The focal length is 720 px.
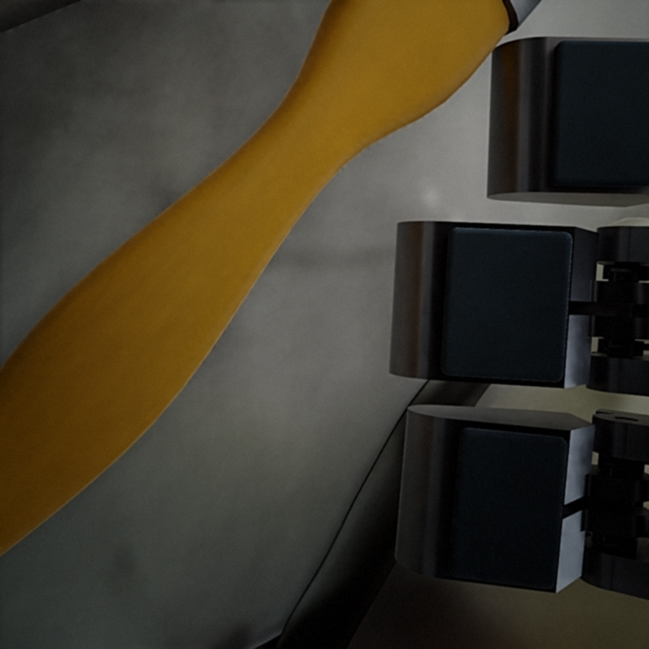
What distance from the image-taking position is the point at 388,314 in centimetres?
17.6

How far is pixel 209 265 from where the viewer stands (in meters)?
0.097

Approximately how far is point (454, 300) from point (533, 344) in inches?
0.52

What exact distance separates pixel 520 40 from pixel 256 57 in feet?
0.174

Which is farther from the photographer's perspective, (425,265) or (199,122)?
(199,122)

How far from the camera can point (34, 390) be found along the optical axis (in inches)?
3.53

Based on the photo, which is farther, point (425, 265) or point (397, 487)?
point (397, 487)

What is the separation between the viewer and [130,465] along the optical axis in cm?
14.8

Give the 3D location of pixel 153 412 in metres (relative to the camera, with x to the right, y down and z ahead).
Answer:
(-0.023, 0.012, 0.097)

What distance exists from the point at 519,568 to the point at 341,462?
0.077m

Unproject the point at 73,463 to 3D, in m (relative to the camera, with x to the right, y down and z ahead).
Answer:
(-0.032, 0.018, 0.093)

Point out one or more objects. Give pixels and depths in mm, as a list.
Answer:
- yellow brush [149, 317]: 94 mm

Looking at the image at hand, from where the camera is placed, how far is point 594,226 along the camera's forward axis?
0.210 meters

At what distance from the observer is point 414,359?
11.2 cm

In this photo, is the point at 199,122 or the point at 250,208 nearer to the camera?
the point at 250,208

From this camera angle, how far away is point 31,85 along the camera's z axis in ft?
0.403

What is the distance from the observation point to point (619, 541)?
0.372ft

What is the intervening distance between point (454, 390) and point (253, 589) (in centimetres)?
7.1
